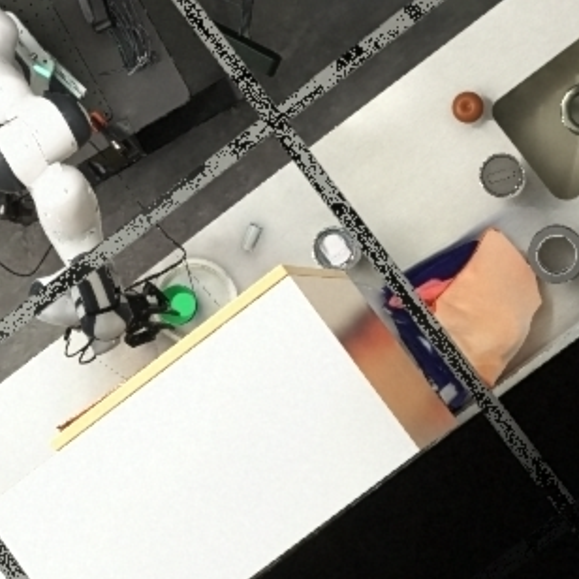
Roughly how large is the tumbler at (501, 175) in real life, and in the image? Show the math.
Physical size ≈ 9.0 cm
Opposite edges: (486, 159), (518, 192)
Size in the image = √((518 − 486)² + (192 − 159)²) = 46 px
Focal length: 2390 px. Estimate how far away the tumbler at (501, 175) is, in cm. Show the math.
Distance = focal length × physical size ÷ size in the image = 2390 × 9.0 ÷ 46 = 467.6 cm
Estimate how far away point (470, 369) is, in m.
2.94
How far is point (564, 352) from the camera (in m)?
5.62
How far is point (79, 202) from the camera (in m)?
4.27
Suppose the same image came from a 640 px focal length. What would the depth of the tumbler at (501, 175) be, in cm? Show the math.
Distance = focal length × physical size ÷ size in the image = 640 × 9.0 ÷ 46 = 125.2 cm
